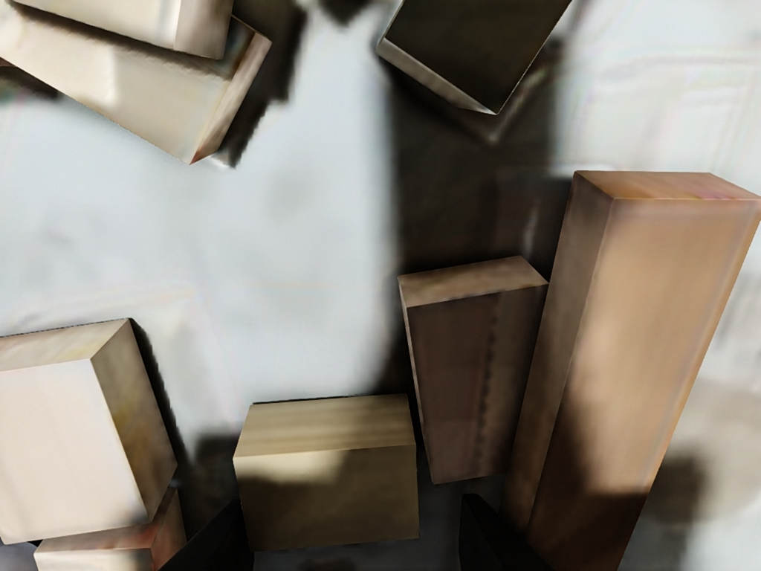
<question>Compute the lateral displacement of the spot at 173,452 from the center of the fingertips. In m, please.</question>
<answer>0.035 meters to the left</answer>
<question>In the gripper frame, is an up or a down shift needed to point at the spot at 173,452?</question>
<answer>up</answer>
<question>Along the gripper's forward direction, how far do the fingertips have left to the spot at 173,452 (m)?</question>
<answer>0.006 meters</answer>
